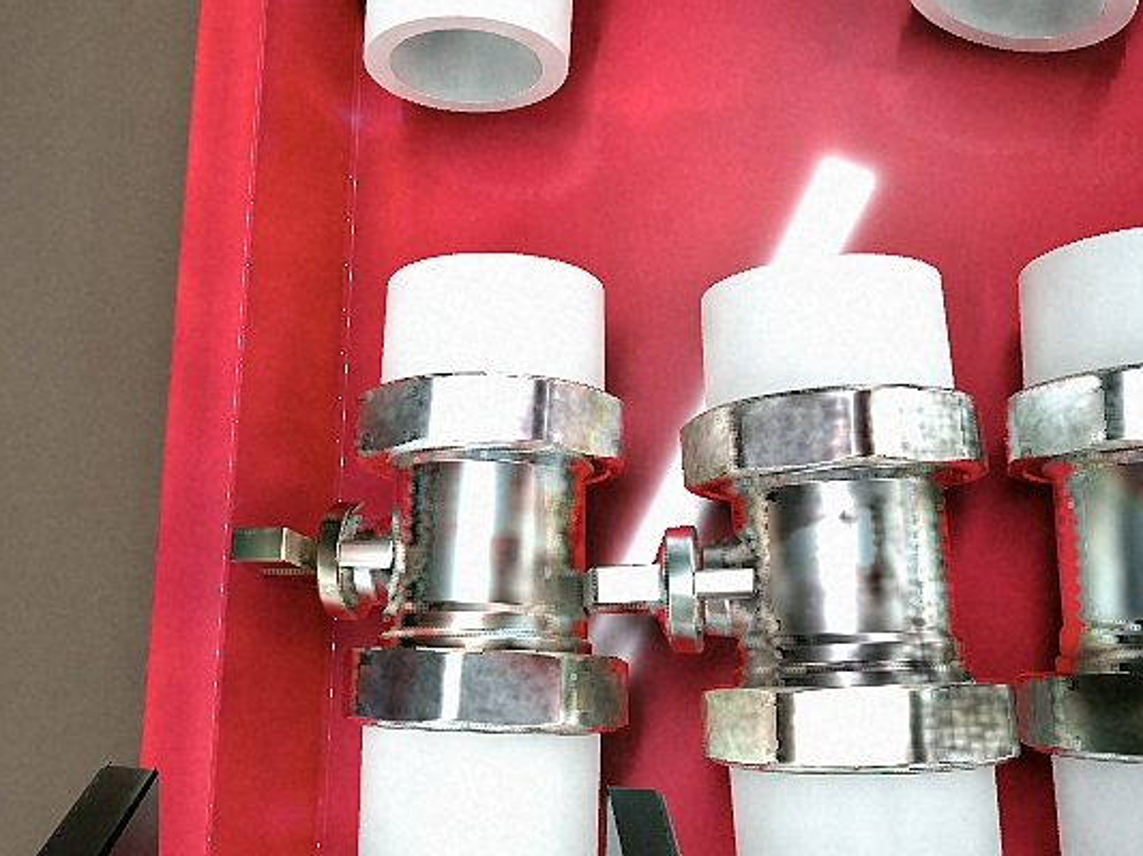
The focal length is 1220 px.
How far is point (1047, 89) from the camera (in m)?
0.239
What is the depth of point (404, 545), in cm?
20.9
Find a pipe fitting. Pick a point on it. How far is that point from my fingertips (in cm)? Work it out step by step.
Where the fingertips would meet: pixel (394, 843), depth: about 16.1 cm
Pipe fitting: pixel (481, 571), depth: about 20.1 cm
Forward = object depth - fingertip depth = 20.1 - 16.1 = 4.0 cm
Right of the fingertips: about 1.2 cm
Down from the fingertips: about -3.1 cm
Distance = sqrt(forward^2 + right^2 + down^2) = sqrt(4.0^2 + 1.2^2 + (-3.1)^2) = 5.2 cm
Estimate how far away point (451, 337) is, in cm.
20.7
